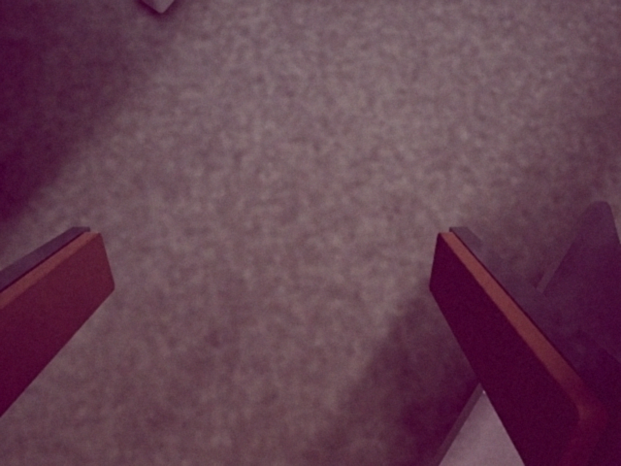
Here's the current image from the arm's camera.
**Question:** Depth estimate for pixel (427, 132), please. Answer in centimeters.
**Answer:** 41.2

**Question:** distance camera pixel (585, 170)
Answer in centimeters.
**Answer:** 41.4

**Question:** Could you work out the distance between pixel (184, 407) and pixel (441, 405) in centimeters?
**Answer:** 26.7

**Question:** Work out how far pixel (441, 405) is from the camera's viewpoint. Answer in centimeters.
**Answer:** 37.6

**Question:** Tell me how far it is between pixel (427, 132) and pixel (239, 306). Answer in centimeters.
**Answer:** 28.9

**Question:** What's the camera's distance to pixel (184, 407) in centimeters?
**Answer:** 36.5

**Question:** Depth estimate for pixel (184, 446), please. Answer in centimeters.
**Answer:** 36.1

